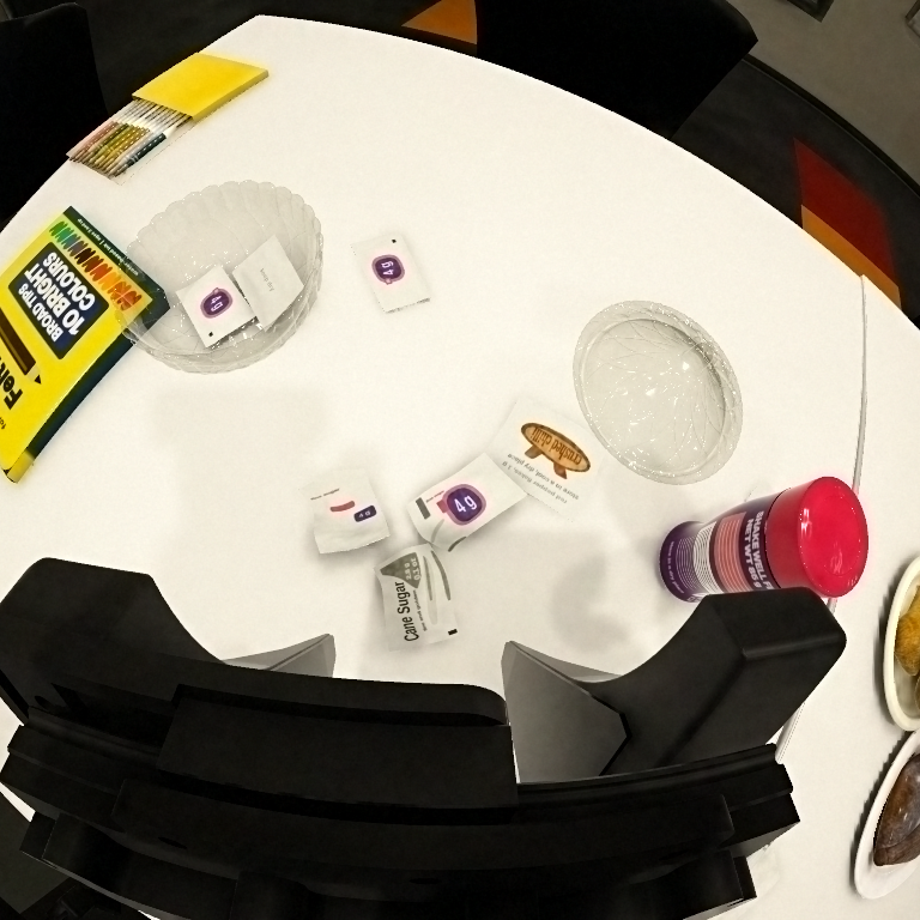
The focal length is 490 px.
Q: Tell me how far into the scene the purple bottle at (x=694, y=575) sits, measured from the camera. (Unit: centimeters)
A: 22.4 centimeters
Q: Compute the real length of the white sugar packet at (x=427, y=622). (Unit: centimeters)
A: 5.1 centimeters
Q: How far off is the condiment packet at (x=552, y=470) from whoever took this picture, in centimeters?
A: 26.8 centimeters
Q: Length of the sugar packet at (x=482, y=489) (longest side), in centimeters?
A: 5.5 centimeters
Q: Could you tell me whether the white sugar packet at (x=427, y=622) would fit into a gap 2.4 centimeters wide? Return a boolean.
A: false
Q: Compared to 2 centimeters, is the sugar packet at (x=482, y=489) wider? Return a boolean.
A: true
